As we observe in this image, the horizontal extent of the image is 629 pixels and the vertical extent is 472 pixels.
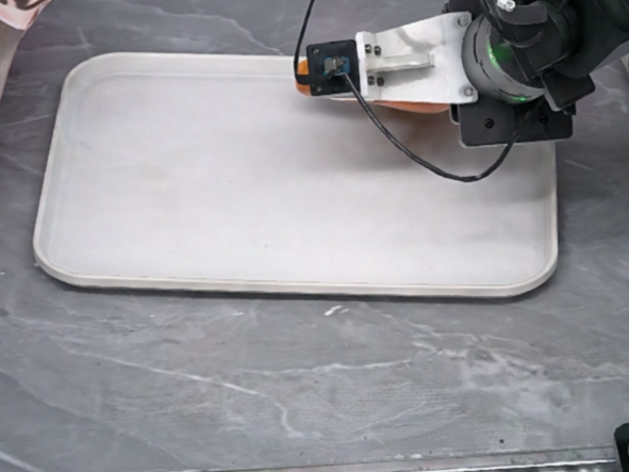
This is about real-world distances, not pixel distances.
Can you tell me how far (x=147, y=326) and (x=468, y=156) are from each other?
24.2 centimetres

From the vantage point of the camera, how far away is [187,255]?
1613 millimetres

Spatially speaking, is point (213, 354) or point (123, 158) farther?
point (123, 158)

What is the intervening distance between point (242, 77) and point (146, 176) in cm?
11.4

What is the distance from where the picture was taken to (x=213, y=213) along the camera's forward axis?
1.642m

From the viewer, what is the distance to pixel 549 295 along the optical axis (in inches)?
62.56

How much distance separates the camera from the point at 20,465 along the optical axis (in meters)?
1.485

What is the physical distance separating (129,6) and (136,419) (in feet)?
1.291

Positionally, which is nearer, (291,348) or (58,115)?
(291,348)

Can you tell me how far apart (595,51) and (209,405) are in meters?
0.301

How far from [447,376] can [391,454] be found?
0.229 ft

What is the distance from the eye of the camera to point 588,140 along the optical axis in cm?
170.2

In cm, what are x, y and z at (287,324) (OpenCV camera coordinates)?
(-1.5, 5.0, 157.1)

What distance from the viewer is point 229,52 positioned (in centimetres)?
177.4

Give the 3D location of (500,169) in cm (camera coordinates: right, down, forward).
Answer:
(11.3, -4.0, 167.3)

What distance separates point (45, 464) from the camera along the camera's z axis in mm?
1486

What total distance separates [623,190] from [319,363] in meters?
0.240

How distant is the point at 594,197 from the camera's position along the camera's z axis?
1658 mm

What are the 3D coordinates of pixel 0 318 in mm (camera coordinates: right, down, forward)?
(-179, 47, 1577)

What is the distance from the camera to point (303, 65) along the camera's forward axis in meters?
1.676
